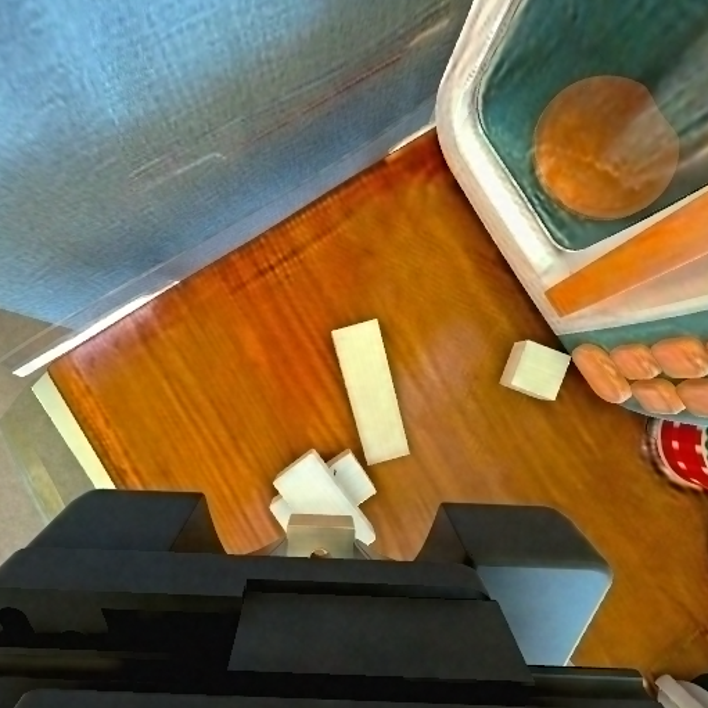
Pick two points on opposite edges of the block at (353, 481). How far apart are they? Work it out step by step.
True size: about 3.1 cm
Endpoints: (337, 455), (365, 498)
Apparent size = sqrt((365 - 337)^2 + (498 - 455)^2) = 51 px
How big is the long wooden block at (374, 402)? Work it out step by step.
True size: about 9.1 cm
Endpoints: (353, 325), (390, 459)
Apparent size = sqrt((390 - 353)^2 + (459 - 325)^2) = 139 px
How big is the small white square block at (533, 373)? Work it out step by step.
True size: about 3.1 cm
Endpoints: (526, 393), (544, 346)
Apparent size = sqrt((544 - 526)^2 + (393 - 346)^2) = 50 px
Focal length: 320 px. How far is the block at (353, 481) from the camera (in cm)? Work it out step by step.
Depth = focal length * true size / apparent size = 320 * 3.1 / 51 = 19.5 cm
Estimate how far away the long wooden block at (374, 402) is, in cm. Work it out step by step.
Depth = focal length * true size / apparent size = 320 * 9.1 / 139 = 20.9 cm
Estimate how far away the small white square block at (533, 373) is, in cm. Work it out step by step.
Depth = focal length * true size / apparent size = 320 * 3.1 / 50 = 19.8 cm
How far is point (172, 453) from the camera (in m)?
0.214
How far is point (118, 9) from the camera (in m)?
0.201
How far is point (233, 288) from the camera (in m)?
0.215
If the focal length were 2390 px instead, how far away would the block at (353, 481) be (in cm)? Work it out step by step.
Depth = focal length * true size / apparent size = 2390 * 3.1 / 51 = 145.3 cm
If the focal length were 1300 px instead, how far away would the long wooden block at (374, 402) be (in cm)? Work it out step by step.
Depth = focal length * true size / apparent size = 1300 * 9.1 / 139 = 85.1 cm
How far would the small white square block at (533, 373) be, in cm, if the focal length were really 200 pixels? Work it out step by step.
Depth = focal length * true size / apparent size = 200 * 3.1 / 50 = 12.4 cm
